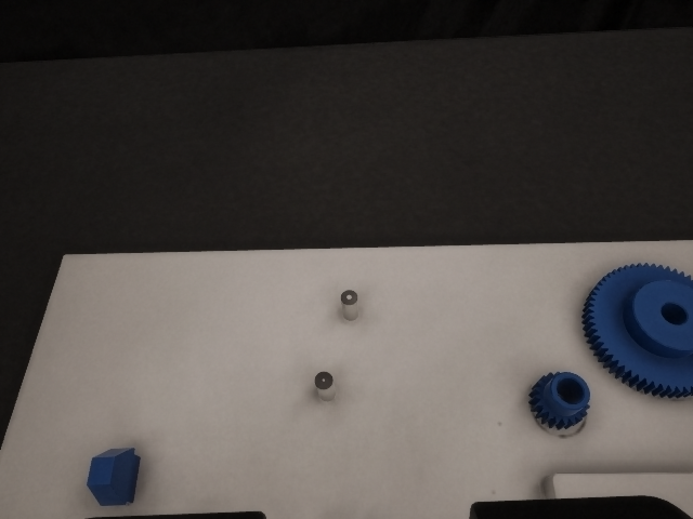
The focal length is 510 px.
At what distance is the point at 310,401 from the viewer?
0.229 m

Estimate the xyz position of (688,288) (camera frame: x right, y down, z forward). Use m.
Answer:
(0.150, 0.013, 0.226)

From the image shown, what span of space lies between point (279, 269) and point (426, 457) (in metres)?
0.114

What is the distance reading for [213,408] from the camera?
23.0cm

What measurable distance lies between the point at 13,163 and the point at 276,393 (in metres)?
0.229

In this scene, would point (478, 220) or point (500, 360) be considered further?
point (478, 220)

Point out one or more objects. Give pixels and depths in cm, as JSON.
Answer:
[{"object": "blue block", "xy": [115, 491], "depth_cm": 19.4}, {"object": "large blue gear", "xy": [651, 354], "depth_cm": 22.3}, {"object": "small blue gear", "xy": [554, 406], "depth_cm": 20.7}]

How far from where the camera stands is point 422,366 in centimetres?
23.5

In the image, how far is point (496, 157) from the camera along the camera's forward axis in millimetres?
303

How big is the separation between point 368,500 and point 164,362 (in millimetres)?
112

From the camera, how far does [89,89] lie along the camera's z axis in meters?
0.350

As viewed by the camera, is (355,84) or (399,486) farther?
(355,84)

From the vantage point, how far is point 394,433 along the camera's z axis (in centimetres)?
22.1

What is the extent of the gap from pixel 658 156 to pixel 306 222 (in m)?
0.207

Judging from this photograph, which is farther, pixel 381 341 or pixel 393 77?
pixel 393 77

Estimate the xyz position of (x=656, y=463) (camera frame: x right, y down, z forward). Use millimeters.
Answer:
(127, 83, 210)

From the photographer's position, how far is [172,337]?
24.8 cm

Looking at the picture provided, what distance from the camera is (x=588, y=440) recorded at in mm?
216
